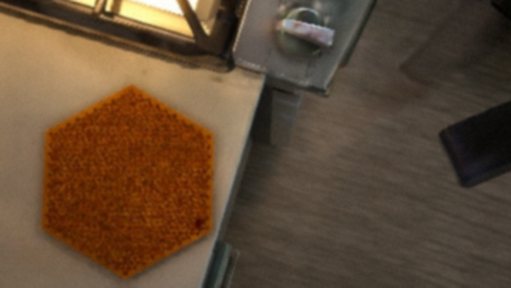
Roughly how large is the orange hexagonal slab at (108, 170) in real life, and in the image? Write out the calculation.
Actual span ≈ 19.4 cm
Edges: (45, 132), (210, 231)
Span in the image = √((210 − 45)² + (231 − 132)²) = 192 px
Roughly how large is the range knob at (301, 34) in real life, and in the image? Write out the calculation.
Actual span ≈ 5.3 cm
Edges: (283, 51), (321, 17)
Span in the image = √((321 − 283)² + (51 − 17)²) = 51 px
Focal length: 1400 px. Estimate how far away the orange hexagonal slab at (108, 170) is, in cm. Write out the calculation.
Depth = focal length × actual span ÷ span in the image = 1400 × 19.4 ÷ 192 = 141.5 cm
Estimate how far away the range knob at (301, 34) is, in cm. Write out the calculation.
Depth = focal length × actual span ÷ span in the image = 1400 × 5.3 ÷ 51 = 145.5 cm
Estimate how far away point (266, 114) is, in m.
1.85
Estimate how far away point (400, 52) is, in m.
2.35
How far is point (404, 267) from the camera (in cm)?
229.8
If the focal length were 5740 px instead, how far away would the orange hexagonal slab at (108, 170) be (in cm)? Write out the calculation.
Depth = focal length × actual span ÷ span in the image = 5740 × 19.4 ÷ 192 = 580.0 cm
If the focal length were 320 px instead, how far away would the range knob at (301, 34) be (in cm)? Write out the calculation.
Depth = focal length × actual span ÷ span in the image = 320 × 5.3 ÷ 51 = 33.3 cm
